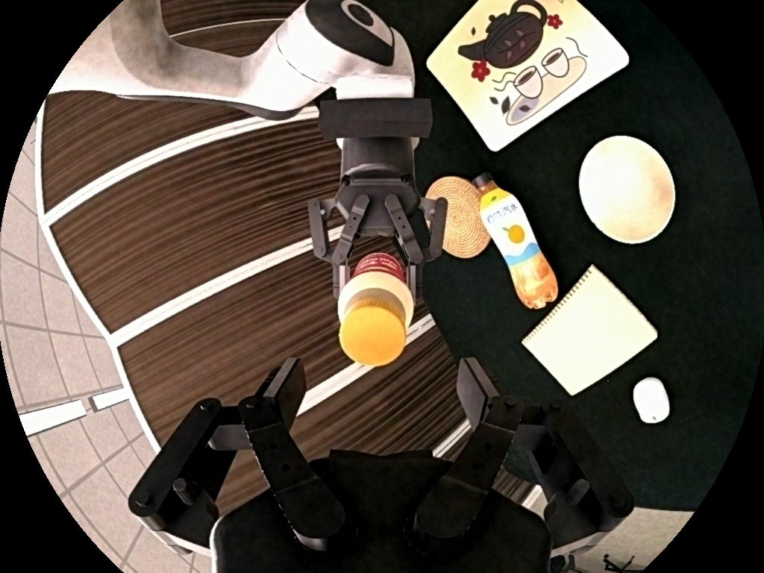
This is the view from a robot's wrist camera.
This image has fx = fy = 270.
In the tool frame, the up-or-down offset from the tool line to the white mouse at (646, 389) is 133 millimeters down.
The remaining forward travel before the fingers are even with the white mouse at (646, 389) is 75 millimeters.
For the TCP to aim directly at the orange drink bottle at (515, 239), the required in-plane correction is 184 millimeters right and 64 millimeters up.
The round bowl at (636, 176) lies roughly 354 millimeters from the fingertips.
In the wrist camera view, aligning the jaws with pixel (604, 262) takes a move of 311 millimeters right and 45 millimeters up.
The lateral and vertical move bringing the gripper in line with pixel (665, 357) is 421 millimeters right and 78 millimeters down.
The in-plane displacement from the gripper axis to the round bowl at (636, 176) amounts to 302 millimeters right and 158 millimeters up.
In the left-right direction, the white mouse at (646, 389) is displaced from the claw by 404 millimeters right.
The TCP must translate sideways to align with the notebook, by 332 millimeters right.
